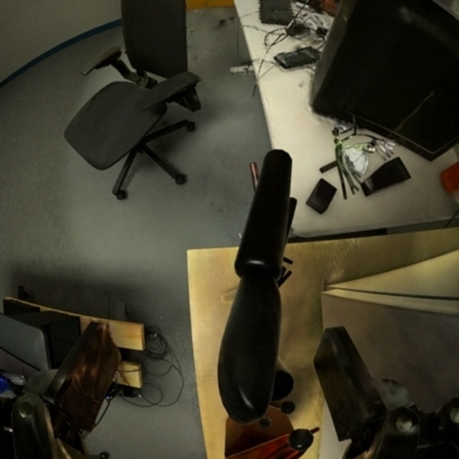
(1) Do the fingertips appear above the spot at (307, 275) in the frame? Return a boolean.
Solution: False.
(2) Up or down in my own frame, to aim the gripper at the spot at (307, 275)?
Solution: Down.
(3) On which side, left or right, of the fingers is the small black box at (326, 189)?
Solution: Right.
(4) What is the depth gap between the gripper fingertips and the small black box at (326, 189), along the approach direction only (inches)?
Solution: 15 in.
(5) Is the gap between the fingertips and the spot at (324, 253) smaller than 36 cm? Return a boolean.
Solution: True
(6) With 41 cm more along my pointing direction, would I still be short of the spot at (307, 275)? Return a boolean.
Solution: False
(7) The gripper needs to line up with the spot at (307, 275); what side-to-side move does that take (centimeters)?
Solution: Right 11 cm.
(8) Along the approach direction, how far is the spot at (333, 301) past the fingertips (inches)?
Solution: 4 in.
